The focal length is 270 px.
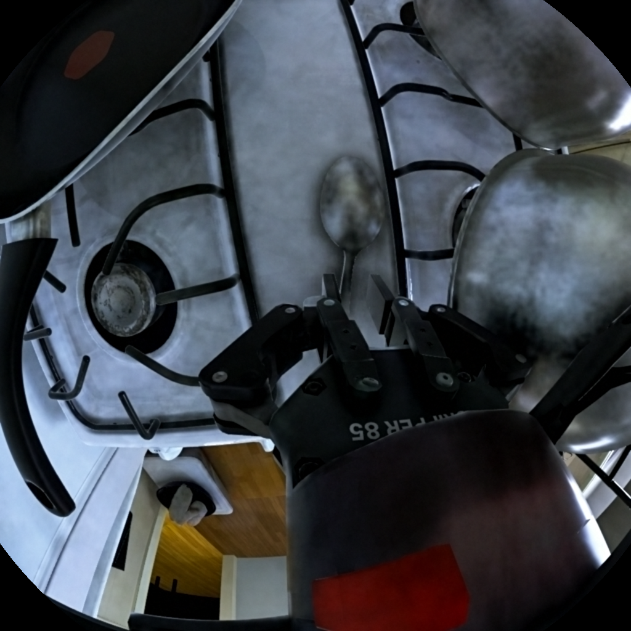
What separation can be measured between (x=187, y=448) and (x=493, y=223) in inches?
65.70

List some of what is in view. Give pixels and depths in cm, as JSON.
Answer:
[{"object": "silver spoon", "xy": [354, 193], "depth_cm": 14.6}, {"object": "stove grate", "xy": [374, 105], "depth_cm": 14.3}]

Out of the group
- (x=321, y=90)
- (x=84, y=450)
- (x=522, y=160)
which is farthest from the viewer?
(x=84, y=450)

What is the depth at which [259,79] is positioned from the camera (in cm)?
13.0

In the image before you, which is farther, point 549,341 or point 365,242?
point 365,242

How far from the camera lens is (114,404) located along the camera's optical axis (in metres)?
0.211

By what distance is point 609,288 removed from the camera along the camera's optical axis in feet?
0.181

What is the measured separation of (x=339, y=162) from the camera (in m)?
0.152

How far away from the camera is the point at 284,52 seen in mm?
125

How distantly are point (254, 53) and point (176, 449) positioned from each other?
15.28 inches

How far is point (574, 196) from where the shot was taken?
67 millimetres

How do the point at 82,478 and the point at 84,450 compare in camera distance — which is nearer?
the point at 82,478

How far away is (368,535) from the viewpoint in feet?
0.098

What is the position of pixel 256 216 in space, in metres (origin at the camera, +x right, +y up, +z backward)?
(-0.038, 0.063, -0.161)

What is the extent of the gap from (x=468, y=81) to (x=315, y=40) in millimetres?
112

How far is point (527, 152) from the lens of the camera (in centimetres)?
11.5

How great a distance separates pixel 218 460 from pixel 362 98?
5.659ft

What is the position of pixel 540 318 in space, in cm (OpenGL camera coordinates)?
(9.2, -0.1, -8.3)
